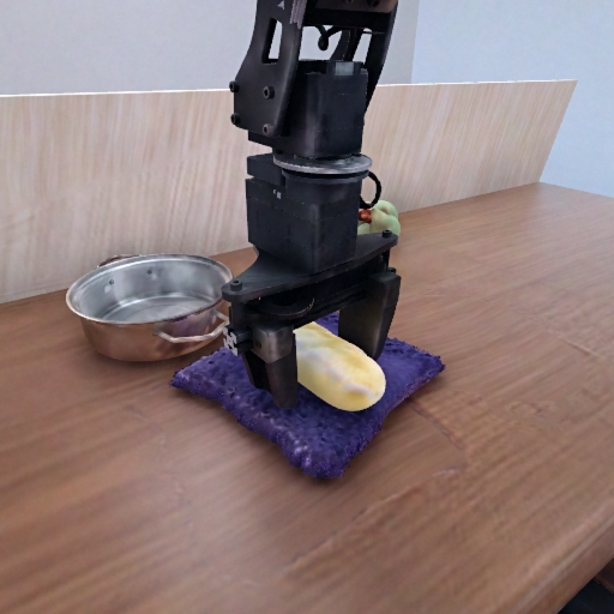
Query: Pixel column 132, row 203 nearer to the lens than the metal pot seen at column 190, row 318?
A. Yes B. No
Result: B. No
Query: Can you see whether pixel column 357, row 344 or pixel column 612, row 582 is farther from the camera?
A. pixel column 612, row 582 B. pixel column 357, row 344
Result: B. pixel column 357, row 344
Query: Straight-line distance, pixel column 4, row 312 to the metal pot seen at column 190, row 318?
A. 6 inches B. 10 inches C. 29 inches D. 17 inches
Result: A. 6 inches
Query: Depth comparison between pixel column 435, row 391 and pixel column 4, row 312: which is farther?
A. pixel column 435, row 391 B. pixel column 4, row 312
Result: B. pixel column 4, row 312
